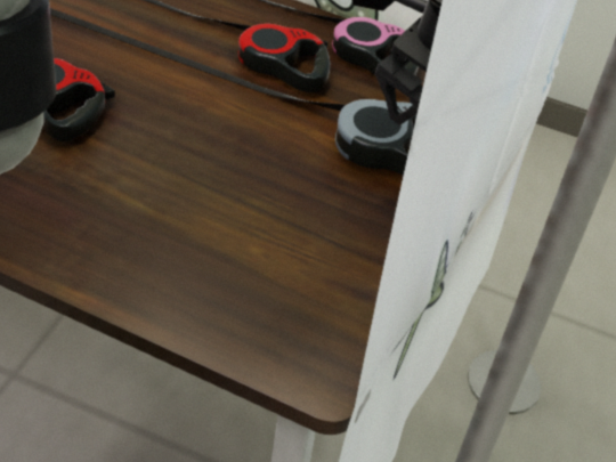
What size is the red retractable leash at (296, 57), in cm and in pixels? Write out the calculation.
True span ~ 12.5 cm
Edges: (240, 34), (329, 71)
Span in the image = sqrt((329 - 240)**2 + (71 - 34)**2) = 96 px
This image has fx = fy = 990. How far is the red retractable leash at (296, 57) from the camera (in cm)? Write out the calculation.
Depth = focal length * true span / span in the image = 990 * 12.5 / 96 = 128.9 cm
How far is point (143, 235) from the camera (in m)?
1.030
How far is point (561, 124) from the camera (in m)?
2.430
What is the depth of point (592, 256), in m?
2.143
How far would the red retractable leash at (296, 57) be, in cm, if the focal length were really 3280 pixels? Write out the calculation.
Depth = focal length * true span / span in the image = 3280 * 12.5 / 96 = 427.1 cm
